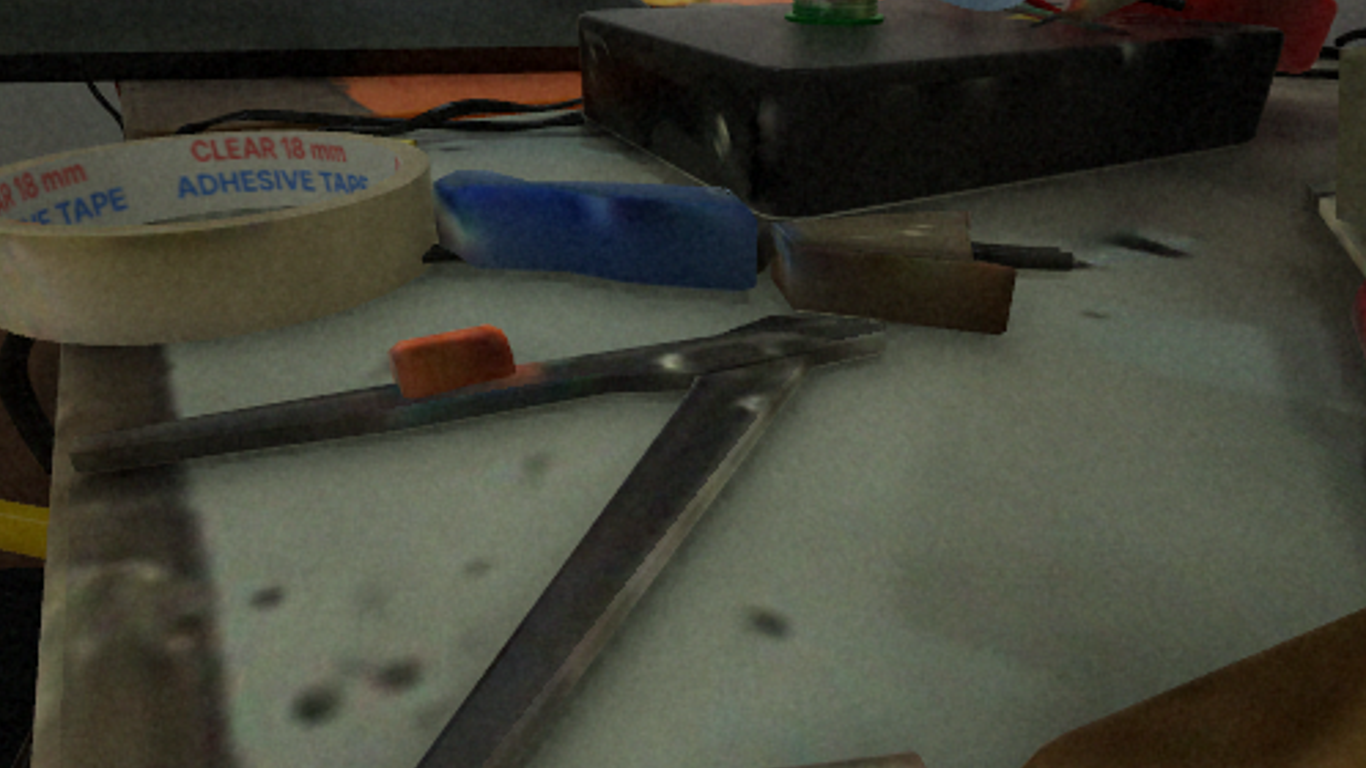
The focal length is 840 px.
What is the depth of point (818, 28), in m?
0.264
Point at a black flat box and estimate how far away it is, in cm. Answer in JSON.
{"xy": [747, 133], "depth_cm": 20.5}
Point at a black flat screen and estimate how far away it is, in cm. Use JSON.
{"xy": [190, 31], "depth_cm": 36.0}
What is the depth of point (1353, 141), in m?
0.179
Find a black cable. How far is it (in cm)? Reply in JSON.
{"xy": [327, 119], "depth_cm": 27.5}
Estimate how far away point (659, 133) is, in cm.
25.0
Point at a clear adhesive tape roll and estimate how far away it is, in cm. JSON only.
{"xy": [1, 226], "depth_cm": 13.7}
